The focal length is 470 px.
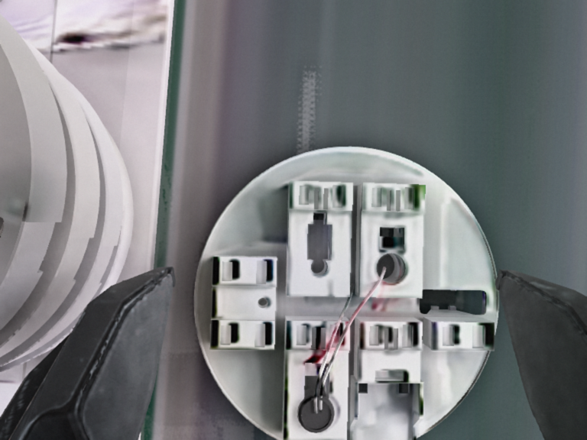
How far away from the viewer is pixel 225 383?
0.155m

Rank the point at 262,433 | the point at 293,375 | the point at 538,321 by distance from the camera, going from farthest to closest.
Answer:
the point at 262,433, the point at 293,375, the point at 538,321

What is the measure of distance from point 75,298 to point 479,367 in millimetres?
133

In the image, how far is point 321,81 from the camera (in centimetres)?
17.5

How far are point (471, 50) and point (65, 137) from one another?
14.7 centimetres

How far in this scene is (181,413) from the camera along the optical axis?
0.168 metres

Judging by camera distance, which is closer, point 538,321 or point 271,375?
point 538,321

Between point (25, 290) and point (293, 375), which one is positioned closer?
point (25, 290)

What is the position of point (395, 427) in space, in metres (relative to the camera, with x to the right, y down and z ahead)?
(0.035, 0.071, 0.159)

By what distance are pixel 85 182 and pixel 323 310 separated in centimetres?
8.5

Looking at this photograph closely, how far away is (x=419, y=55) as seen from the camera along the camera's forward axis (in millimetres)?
178

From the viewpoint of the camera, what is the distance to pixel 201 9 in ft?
0.566

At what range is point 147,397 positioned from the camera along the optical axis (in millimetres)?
102

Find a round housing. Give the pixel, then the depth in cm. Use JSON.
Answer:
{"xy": [359, 319], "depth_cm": 15.3}

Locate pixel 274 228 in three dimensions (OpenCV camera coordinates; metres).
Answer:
(-0.006, 0.003, 0.158)

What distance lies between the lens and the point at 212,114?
172mm

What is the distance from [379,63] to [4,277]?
14.1 cm

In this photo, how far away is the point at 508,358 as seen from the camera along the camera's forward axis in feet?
0.580
